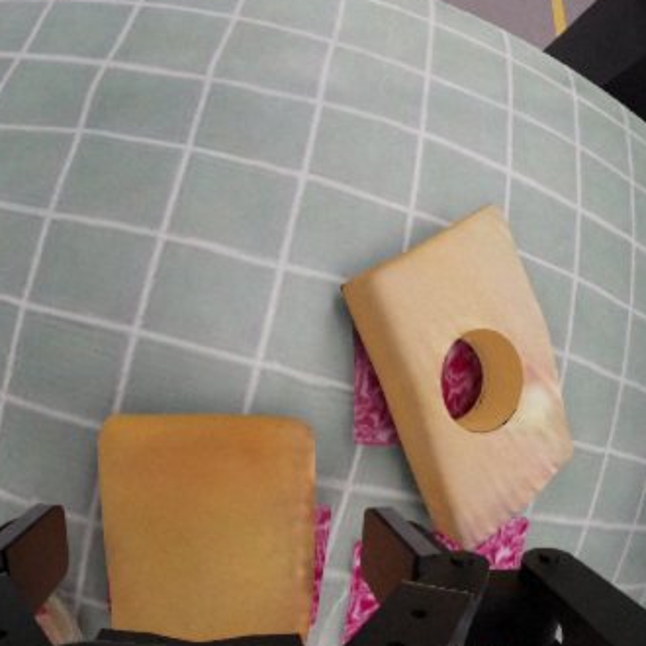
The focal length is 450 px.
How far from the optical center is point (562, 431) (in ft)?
0.511

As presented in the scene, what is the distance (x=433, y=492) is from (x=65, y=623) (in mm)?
146

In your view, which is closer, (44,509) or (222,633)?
(44,509)

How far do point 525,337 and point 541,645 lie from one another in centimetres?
10.5

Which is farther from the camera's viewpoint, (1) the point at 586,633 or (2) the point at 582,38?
(2) the point at 582,38

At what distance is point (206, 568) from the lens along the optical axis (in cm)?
12.7

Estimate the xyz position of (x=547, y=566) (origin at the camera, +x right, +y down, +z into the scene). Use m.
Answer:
(0.047, 0.046, 0.074)

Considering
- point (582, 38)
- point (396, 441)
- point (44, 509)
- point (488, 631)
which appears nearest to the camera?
point (488, 631)

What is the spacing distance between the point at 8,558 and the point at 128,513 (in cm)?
5.4

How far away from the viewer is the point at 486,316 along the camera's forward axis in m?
0.151

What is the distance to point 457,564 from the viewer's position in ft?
0.256

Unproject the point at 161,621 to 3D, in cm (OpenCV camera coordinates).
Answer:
(-5.0, 10.1, 12.3)

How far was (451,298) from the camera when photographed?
149mm

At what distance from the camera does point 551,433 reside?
0.506 ft

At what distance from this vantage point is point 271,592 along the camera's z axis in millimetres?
131

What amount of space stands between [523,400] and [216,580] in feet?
0.398

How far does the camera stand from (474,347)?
0.600 feet
